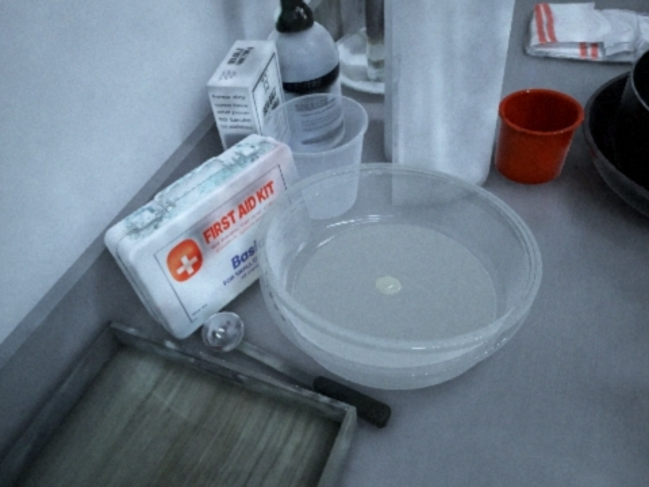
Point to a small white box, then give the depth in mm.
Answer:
(241, 73), 558 mm

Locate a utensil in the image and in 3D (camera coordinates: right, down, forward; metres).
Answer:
(371,410), at (0.040, 0.144, 0.456)

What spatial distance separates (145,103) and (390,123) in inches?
11.43

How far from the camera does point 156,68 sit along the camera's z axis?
0.542 meters

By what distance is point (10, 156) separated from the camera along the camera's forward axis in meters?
0.407

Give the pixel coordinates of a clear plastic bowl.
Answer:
(358, 288)

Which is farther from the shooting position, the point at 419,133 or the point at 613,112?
the point at 613,112

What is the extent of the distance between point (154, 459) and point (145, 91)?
0.355 m

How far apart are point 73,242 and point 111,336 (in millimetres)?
103

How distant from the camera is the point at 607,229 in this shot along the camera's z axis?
591 mm

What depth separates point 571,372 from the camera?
1.577 ft

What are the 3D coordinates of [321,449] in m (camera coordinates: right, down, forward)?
(-0.003, 0.174, 0.447)

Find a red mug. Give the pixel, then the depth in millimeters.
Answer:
(532, 134), 596 millimeters

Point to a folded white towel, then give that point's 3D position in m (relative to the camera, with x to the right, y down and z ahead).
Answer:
(598, 26), at (0.428, -0.340, 0.844)

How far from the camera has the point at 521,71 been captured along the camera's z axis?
32.44 inches

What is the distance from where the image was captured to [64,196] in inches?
18.34

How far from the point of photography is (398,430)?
1.501ft

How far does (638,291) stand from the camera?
533 mm

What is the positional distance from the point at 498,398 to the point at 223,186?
31.4 centimetres

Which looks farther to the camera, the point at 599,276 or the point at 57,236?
the point at 599,276

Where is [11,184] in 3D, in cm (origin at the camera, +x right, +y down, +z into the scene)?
(-25.1, -4.7, 41.3)

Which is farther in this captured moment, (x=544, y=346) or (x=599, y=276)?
(x=599, y=276)
